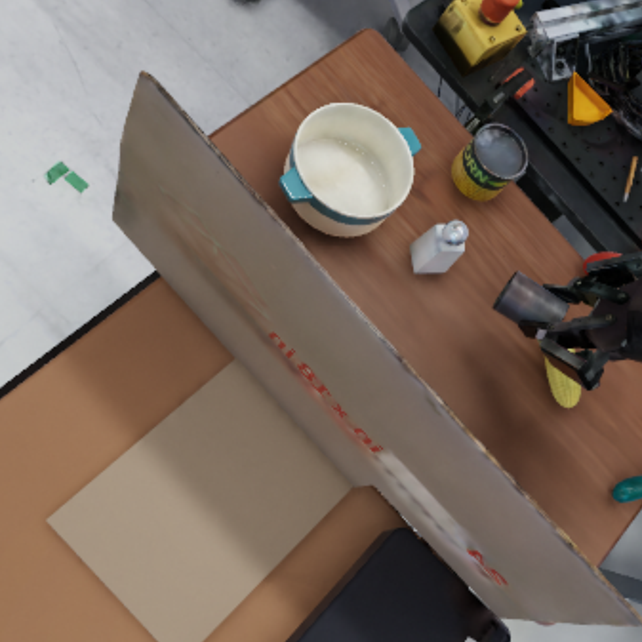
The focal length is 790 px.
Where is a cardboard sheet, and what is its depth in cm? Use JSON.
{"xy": [290, 420], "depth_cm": 87.9}
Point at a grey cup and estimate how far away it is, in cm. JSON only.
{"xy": [522, 301], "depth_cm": 75.8}
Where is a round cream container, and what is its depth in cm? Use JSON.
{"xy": [343, 166], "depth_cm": 83.9}
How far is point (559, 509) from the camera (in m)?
0.82
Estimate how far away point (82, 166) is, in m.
1.54
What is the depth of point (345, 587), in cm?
80.8
